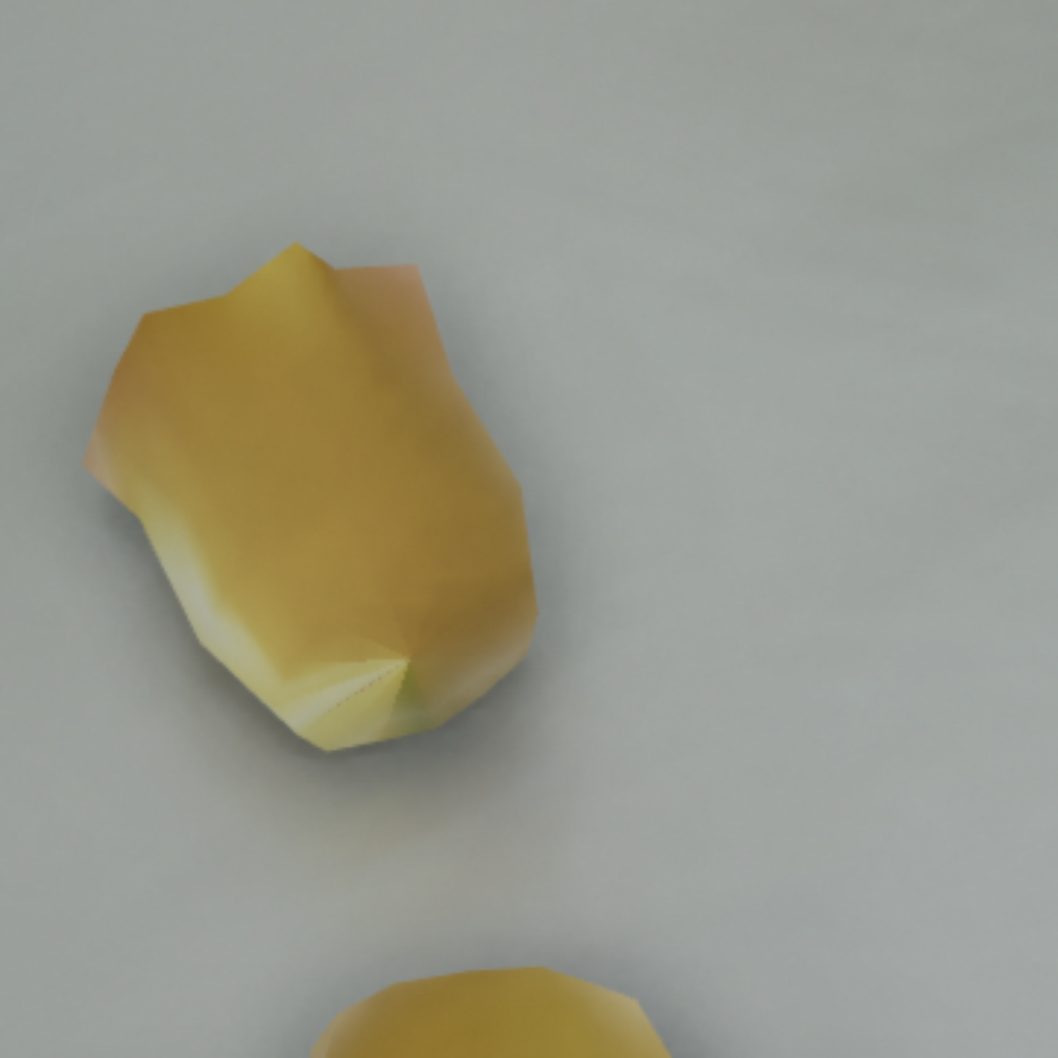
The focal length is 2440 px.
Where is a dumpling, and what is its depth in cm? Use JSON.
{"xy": [320, 417], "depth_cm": 18.5}
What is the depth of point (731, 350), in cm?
22.0
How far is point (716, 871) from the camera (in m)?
0.192
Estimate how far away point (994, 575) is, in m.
0.206
